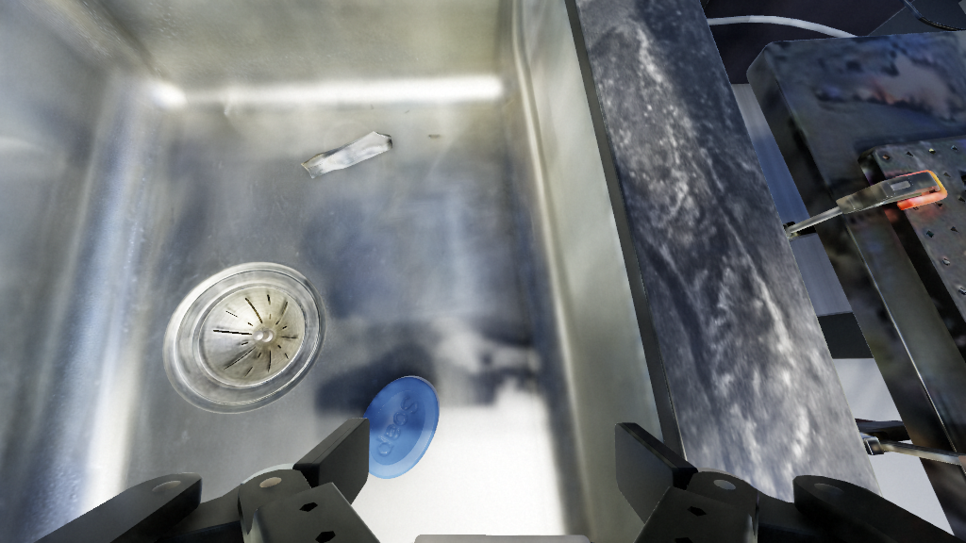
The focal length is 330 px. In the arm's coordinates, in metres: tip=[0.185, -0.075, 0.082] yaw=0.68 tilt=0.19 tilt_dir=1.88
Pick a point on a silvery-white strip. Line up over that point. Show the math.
Silvery-white strip: at (322, 164)
Going straight down, the gripper lands at: (473, 396)
Error right in the image: about -0.151 m
Error up in the image: about 0.219 m
Image right, in the arm's axes = (cos(yaw), sin(yaw)) = (cos(0.68), sin(0.68)) = (0.778, 0.629)
Image up, in the arm's axes = (-sin(yaw), cos(yaw)) = (-0.629, 0.778)
Move = error right * image right + error up * image up = -0.151 * (0.778, 0.629) + 0.219 * (-0.629, 0.778) = (-0.255, 0.075) m
Goal = tip + move = (0.185, -0.075) + (-0.255, 0.075) = (-0.070, 0.000) m
Distance to move = sqrt((-0.255)^2 + 0.075^2) = 0.266 m
Lined up before the move (within 0.02 m)? 0.266 >= 0.02, so no
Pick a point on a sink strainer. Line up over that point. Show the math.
Sink strainer: at (240, 331)
Going straight down, the gripper lands at: (473, 396)
Error right in the image: about -0.218 m
Error up in the image: about 0.058 m
Image right, in the arm's axes = (cos(yaw), sin(yaw)) = (cos(0.68), sin(0.68)) = (0.778, 0.629)
Image up, in the arm's axes = (-sin(yaw), cos(yaw)) = (-0.629, 0.778)
Move = error right * image right + error up * image up = -0.218 * (0.778, 0.629) + 0.058 * (-0.629, 0.778) = (-0.206, -0.092) m
Goal = tip + move = (0.185, -0.075) + (-0.206, -0.092) = (-0.021, -0.167) m
Distance to move = sqrt((-0.206)^2 + (-0.092)^2) = 0.226 m
Lined up before the move (within 0.02 m)? 0.226 >= 0.02, so no
